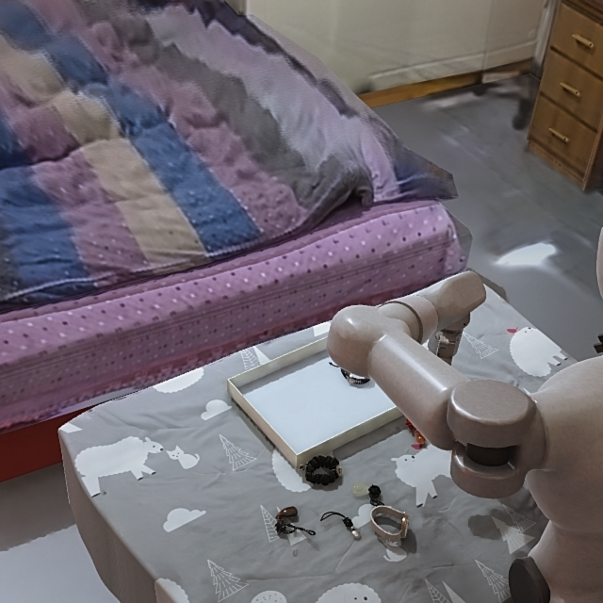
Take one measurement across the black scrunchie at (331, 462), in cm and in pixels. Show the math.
True size ~ 6.0 cm
Opposite edges: (314, 456), (328, 484)
Size in pixels = sqrt((328 - 314)**2 + (484 - 456)**2) = 31 px
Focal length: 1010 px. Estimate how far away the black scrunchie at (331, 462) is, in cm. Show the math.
Depth = focal length * true size / size in pixels = 1010 * 6.0 / 31 = 195.5 cm
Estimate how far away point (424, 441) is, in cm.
194.9
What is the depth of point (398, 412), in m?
1.99
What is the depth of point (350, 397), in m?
2.04
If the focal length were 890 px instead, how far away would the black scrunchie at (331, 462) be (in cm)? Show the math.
Depth = focal length * true size / size in pixels = 890 * 6.0 / 31 = 172.3 cm
